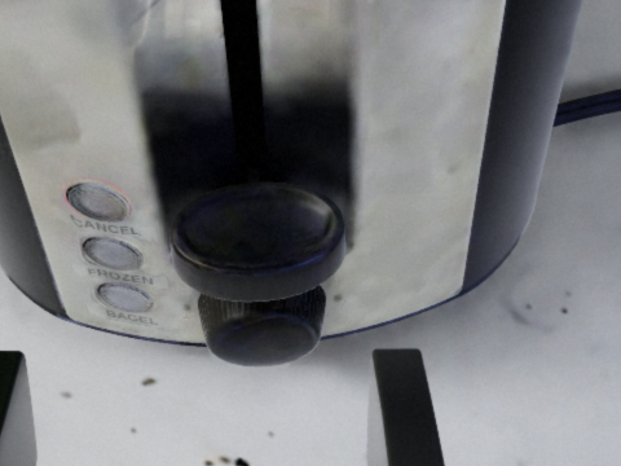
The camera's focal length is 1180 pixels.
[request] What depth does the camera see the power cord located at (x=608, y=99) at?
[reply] 34.4cm
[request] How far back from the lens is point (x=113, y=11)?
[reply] 19.4cm
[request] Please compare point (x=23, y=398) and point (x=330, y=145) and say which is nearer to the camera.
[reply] Point (x=23, y=398)
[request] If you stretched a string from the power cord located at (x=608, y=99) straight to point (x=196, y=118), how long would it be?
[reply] 15.7cm
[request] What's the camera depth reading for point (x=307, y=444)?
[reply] 30.2cm
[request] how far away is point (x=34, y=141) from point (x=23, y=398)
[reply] 7.5cm
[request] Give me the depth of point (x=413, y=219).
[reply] 26.0cm
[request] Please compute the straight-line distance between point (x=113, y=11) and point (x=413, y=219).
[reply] 9.1cm
